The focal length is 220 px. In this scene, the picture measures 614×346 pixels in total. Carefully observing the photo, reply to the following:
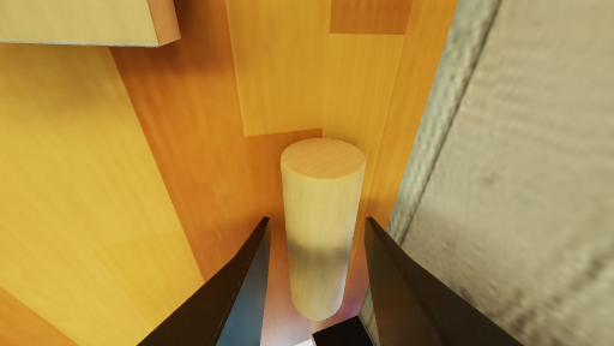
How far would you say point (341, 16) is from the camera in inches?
2.72

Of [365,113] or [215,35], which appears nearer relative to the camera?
[215,35]

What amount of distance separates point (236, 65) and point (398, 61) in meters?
0.059

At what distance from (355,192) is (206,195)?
5.7 cm

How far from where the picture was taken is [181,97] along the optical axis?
66mm

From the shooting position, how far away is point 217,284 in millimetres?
61

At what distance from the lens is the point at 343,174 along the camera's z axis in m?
0.066

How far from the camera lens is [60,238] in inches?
2.99

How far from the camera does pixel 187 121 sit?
7.0 centimetres

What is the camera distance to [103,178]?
0.231 feet

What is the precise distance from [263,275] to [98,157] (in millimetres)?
66

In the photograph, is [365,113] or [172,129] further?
[365,113]

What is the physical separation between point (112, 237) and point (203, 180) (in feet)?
0.130

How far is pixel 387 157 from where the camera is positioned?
0.109m

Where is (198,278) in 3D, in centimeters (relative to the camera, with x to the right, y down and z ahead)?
(-5.3, 5.2, 10.9)

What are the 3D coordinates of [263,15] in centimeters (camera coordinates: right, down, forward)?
(-1.2, -4.4, 6.2)

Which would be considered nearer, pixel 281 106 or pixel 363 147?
pixel 281 106
